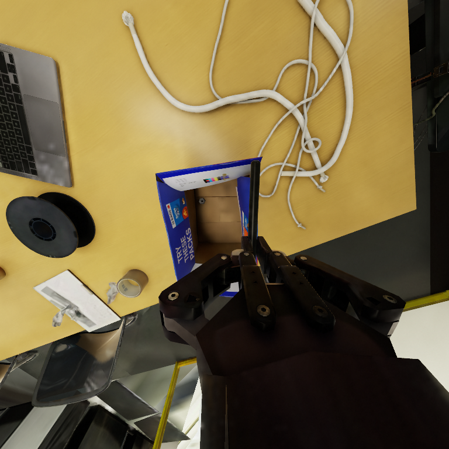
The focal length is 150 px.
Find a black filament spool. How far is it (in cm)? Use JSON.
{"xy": [66, 221], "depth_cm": 44.5}
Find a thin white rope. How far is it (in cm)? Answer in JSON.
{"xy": [335, 68], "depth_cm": 34.4}
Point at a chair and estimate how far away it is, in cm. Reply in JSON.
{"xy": [89, 353], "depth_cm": 74.3}
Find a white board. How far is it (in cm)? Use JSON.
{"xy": [82, 300], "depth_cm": 64.6}
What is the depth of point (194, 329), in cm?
7.3
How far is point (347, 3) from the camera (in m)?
0.314
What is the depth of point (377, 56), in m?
0.344
